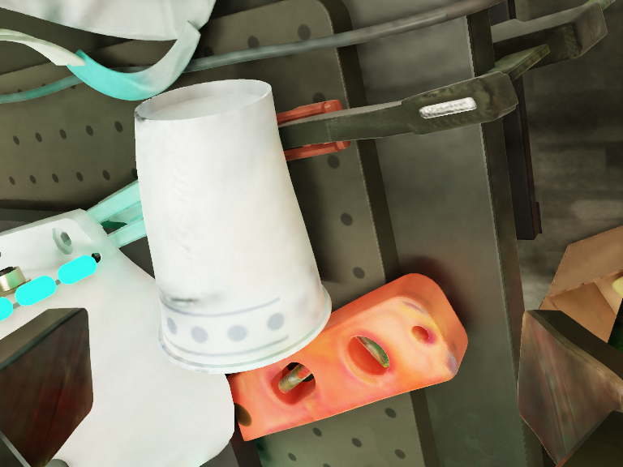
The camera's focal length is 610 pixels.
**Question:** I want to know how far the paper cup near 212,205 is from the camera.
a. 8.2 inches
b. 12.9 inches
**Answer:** a.

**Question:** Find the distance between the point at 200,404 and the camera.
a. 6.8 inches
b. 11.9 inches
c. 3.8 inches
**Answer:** b.

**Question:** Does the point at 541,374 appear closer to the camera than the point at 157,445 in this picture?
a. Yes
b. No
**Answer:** a.

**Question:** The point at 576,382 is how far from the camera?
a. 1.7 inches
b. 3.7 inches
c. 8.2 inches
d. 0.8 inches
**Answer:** b.

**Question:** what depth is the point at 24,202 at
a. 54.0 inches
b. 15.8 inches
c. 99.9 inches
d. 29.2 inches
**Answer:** b.

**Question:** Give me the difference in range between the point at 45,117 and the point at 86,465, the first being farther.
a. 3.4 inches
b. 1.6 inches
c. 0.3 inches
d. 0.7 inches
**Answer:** a.

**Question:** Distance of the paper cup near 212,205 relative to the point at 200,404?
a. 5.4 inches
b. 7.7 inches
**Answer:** a.

